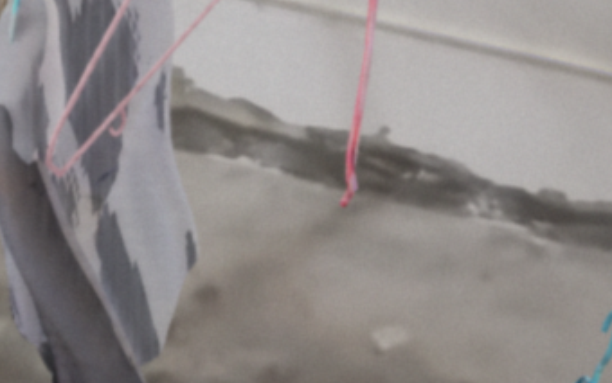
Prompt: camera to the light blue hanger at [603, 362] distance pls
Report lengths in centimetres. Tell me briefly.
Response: The depth is 111 cm.

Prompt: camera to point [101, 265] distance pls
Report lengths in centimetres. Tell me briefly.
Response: The depth is 132 cm.

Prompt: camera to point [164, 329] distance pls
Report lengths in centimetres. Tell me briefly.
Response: The depth is 153 cm.

